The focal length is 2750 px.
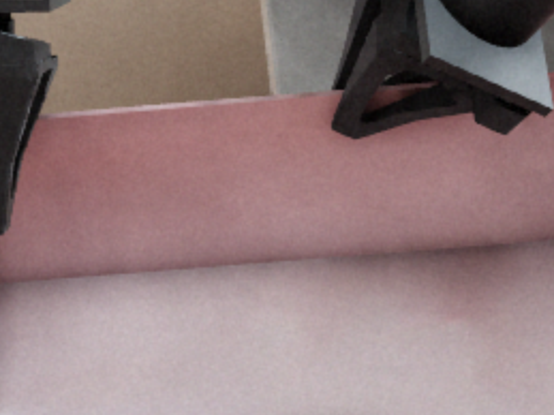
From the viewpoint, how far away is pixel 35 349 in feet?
4.181

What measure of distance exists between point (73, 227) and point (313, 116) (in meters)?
0.131

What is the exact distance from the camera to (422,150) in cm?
124.1

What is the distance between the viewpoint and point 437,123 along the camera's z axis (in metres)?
1.226

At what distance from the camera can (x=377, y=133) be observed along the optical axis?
1229mm

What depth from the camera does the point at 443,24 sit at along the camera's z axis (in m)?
1.134

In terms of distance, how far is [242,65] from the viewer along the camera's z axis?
1.945 m

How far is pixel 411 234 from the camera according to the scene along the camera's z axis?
4.223 feet

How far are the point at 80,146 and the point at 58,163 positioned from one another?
15 mm

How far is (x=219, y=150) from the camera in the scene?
1232mm

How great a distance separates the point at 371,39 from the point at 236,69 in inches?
30.67

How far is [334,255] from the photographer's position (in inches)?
51.04

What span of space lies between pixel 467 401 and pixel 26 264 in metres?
0.216

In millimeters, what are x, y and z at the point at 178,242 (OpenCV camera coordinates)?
(-46, 16, 1282)

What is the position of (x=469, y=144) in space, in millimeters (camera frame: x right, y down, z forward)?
(87, -28, 1239)

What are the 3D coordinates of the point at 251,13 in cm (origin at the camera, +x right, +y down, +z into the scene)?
(-1.9, -13.9, 197.4)
